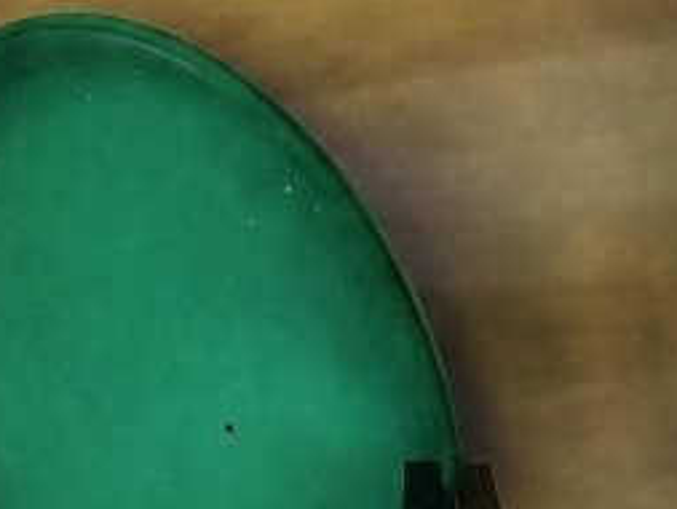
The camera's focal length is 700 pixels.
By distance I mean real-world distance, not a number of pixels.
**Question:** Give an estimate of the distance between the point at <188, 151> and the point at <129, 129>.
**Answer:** 17 mm

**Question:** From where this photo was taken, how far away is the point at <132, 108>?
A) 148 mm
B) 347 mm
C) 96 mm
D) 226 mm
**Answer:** A) 148 mm

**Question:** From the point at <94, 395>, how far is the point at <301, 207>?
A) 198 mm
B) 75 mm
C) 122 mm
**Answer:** B) 75 mm

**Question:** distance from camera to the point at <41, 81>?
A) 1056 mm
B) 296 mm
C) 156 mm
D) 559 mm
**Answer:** C) 156 mm

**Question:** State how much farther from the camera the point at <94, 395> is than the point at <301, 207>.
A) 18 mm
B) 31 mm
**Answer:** B) 31 mm

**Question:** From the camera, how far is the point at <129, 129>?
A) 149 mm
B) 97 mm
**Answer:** A) 149 mm

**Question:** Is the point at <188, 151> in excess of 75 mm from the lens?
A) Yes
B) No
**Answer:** A) Yes

